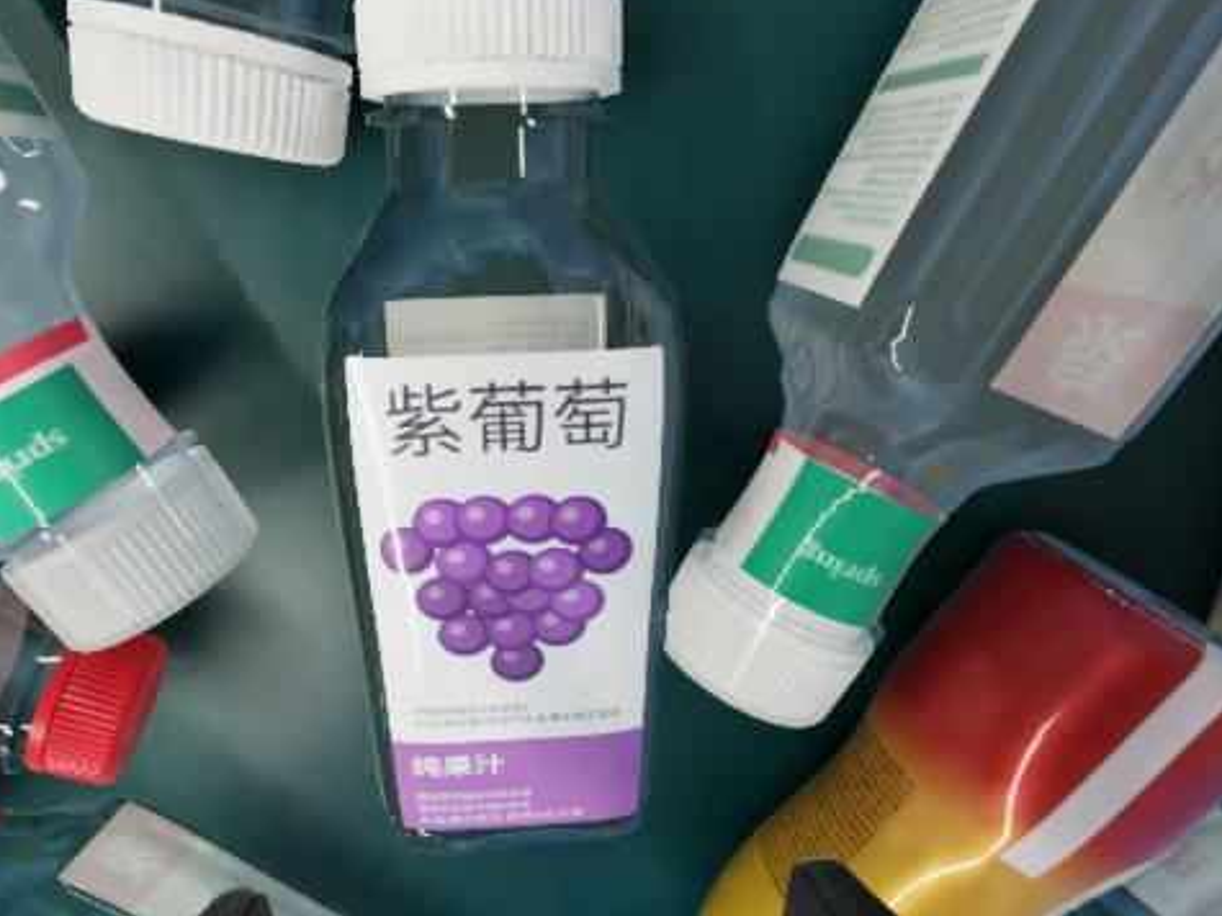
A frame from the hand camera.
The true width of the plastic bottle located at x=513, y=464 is 2.1 in.
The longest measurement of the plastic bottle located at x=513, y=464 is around 5.0 in.
